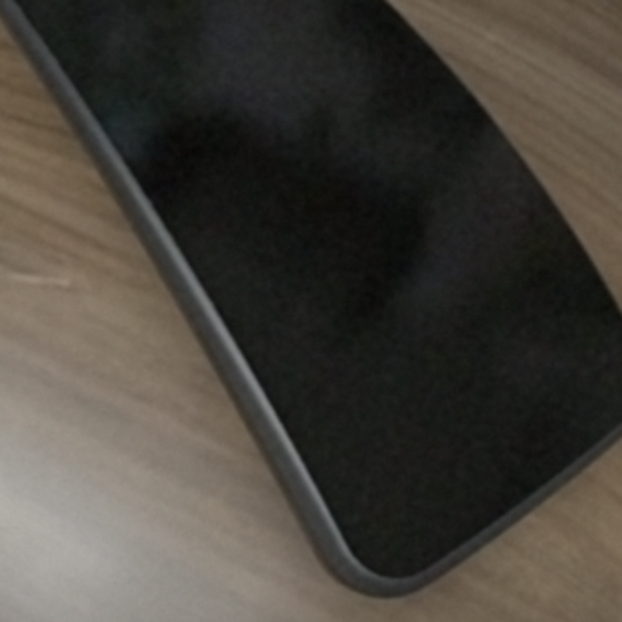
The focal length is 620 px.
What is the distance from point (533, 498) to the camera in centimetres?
9.1

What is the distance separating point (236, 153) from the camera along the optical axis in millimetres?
99

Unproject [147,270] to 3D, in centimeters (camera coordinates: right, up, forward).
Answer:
(-2.6, 0.7, 9.8)

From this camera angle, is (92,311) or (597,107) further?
(597,107)

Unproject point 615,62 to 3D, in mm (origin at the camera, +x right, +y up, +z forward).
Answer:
(91, 75, 160)

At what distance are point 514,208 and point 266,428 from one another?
0.063m

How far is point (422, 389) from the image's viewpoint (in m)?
0.092

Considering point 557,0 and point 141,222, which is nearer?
point 141,222

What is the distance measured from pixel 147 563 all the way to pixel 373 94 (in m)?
0.091

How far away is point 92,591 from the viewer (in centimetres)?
7.7

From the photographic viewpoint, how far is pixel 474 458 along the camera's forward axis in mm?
90

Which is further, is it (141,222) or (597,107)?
(597,107)

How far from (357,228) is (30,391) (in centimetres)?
5.7

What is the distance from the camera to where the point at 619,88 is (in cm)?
15.5

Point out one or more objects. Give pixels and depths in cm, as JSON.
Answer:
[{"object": "black phone", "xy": [418, 395], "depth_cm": 9.1}]

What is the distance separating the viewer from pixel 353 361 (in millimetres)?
90

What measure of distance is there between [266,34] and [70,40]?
0.036 metres

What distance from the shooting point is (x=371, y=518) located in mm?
82
